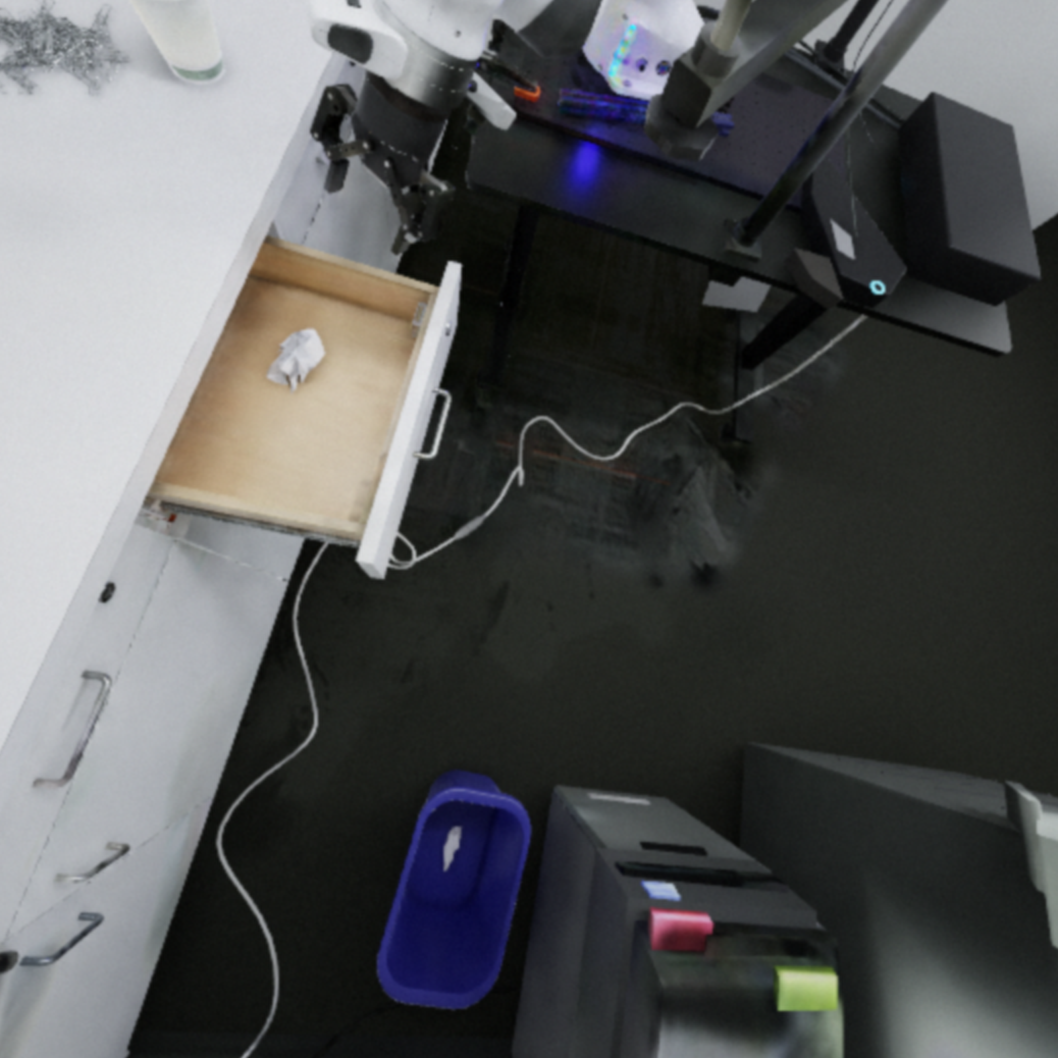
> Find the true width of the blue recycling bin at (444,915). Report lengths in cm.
21
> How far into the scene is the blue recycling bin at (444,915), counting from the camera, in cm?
114
